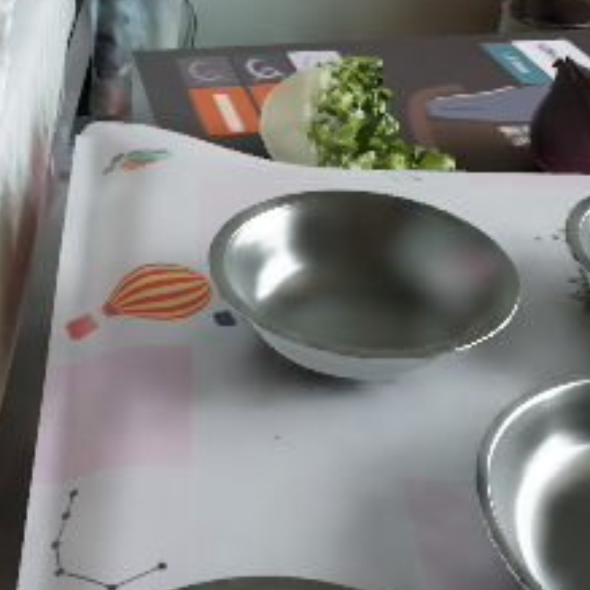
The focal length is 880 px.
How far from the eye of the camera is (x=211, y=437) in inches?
16.50

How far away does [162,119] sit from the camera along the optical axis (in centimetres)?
82.7

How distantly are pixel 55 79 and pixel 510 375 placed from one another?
840 mm

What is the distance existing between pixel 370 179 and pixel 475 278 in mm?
180

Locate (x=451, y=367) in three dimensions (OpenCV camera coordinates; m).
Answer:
(0.082, 0.040, 0.484)

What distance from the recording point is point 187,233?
57.6 cm

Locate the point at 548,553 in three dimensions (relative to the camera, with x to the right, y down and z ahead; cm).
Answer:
(10.7, 11.1, 38.0)

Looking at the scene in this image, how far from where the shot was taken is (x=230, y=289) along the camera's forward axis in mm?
450

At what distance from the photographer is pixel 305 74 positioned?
2.433ft

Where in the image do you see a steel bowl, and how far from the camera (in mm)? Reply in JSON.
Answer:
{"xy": [378, 311], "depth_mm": 520}

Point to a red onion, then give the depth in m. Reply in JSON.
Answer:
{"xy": [567, 136], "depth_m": 0.757}

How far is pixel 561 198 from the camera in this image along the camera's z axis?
657 mm

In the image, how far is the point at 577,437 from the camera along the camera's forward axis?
433 mm

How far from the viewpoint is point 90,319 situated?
1.670 ft
